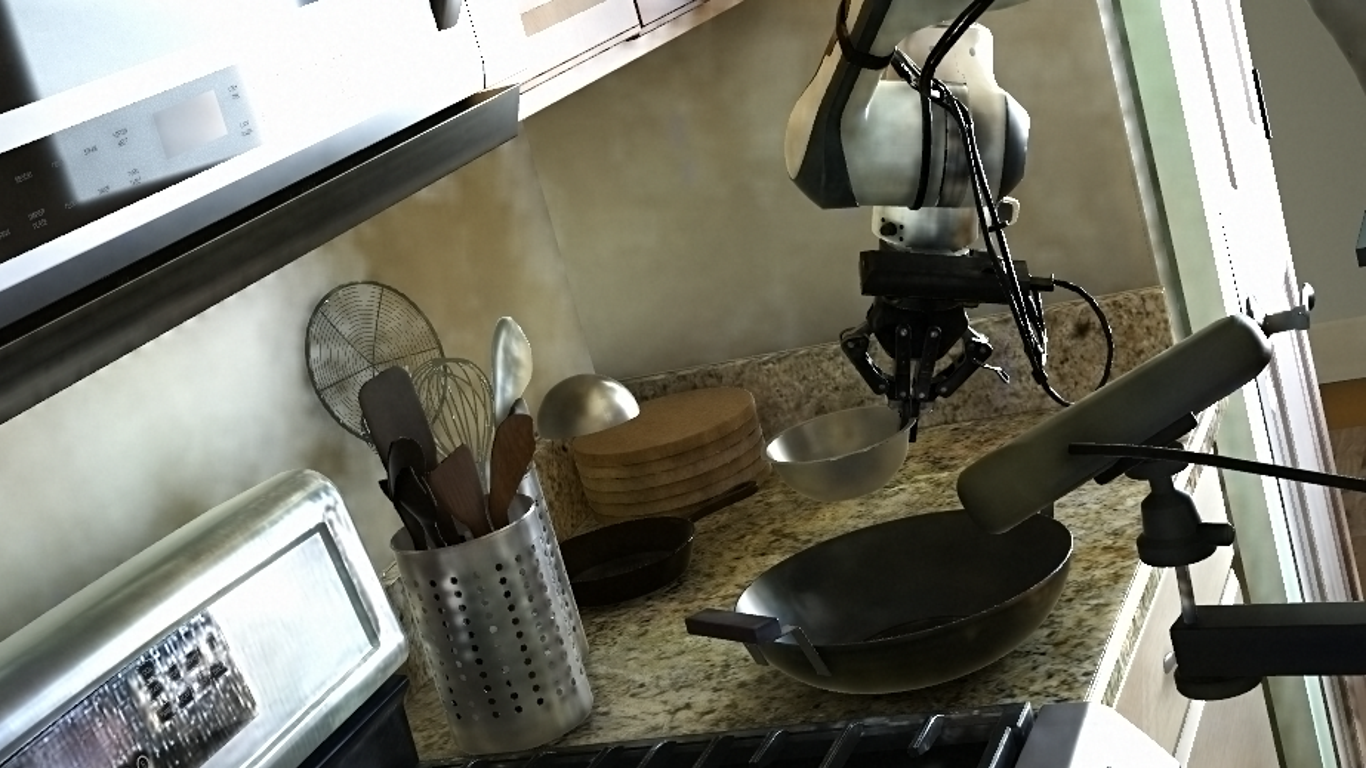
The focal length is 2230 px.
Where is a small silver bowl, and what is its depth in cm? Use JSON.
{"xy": [816, 471], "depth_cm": 185.7}
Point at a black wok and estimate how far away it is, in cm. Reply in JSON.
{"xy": [937, 620], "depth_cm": 179.3}
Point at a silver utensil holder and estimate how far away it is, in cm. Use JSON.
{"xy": [498, 642], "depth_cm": 187.6}
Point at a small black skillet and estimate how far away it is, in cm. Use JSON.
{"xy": [662, 543], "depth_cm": 216.0}
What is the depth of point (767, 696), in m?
1.750
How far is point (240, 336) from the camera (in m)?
1.864
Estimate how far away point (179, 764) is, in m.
1.443
